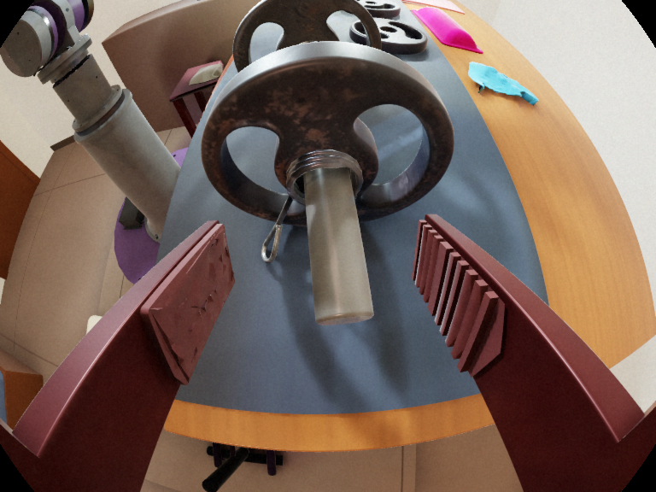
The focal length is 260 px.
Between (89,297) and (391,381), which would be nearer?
(391,381)

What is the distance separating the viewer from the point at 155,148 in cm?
49.8

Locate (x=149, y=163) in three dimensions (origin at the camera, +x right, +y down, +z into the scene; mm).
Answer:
(-411, -190, 492)

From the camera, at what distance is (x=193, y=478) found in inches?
25.28

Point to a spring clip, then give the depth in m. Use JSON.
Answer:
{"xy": [308, 161], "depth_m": 0.128}

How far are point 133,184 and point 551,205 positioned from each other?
2.539ft

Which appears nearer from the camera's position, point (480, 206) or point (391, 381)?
point (391, 381)

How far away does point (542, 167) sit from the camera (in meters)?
0.257

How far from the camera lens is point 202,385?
0.169m

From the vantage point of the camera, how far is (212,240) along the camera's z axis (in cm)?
6.6

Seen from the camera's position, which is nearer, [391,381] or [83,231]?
[391,381]

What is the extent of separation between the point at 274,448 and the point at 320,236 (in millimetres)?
162

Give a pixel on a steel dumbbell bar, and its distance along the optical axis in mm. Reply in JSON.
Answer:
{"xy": [341, 289], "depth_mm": 109}

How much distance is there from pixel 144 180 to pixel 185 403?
0.544m

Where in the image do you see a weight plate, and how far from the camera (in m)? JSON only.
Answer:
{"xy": [299, 112], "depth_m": 0.106}

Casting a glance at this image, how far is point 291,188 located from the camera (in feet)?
0.464

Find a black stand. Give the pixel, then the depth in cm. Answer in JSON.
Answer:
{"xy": [213, 483], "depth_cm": 42.2}

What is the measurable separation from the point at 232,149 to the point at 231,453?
842mm

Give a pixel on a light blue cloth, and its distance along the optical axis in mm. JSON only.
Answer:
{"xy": [496, 79], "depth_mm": 326}

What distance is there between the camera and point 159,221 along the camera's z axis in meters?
0.641

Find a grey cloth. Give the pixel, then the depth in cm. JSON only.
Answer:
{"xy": [198, 79], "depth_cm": 86.0}

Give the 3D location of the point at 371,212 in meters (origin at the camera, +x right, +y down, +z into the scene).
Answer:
(0.033, -0.025, 0.196)

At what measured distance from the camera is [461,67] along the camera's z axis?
34.5cm
